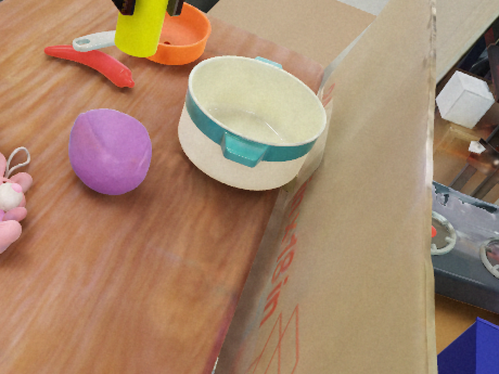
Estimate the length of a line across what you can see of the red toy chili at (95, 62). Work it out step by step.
True size ≈ 8.0 cm
Edge pixels: (58, 45), (132, 79)
Apparent size = √((132 − 58)² + (79 − 45)²) = 81 px
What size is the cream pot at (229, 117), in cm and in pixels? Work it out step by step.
True size ≈ 11.5 cm
Edge pixels: (187, 85), (305, 157)
Apparent size = √((305 − 187)² + (157 − 85)²) = 138 px
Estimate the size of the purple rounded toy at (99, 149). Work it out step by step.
True size ≈ 6.2 cm
Edge pixels: (68, 143), (150, 160)
Apparent size = √((150 − 68)² + (160 − 143)²) = 84 px
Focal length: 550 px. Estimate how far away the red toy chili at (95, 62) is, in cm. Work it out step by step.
Depth = focal length × true size ÷ apparent size = 550 × 8.0 ÷ 81 = 54.3 cm
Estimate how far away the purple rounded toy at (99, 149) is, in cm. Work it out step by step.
Depth = focal length × true size ÷ apparent size = 550 × 6.2 ÷ 84 = 40.6 cm
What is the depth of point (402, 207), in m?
0.28
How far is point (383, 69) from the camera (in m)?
0.47
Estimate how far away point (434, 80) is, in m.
0.35
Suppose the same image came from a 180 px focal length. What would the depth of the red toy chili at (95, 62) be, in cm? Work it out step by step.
Depth = focal length × true size ÷ apparent size = 180 × 8.0 ÷ 81 = 17.8 cm
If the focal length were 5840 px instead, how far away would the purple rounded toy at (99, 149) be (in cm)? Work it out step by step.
Depth = focal length × true size ÷ apparent size = 5840 × 6.2 ÷ 84 = 431.0 cm
